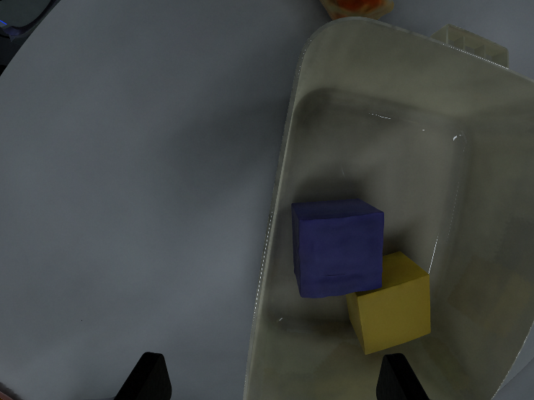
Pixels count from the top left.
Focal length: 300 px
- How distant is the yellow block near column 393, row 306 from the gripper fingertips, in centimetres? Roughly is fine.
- approximately 15 cm
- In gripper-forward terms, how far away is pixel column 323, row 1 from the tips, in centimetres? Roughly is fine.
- approximately 15 cm
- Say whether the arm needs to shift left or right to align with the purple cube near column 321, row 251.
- right
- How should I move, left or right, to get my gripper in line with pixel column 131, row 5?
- left
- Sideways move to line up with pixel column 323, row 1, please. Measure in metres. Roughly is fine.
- right by 0.04 m
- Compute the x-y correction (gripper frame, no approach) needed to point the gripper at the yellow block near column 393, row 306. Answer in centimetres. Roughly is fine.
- right by 9 cm, down by 4 cm
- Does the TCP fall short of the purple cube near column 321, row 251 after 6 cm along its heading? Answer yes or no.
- yes
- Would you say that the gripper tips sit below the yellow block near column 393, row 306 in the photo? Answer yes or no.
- yes
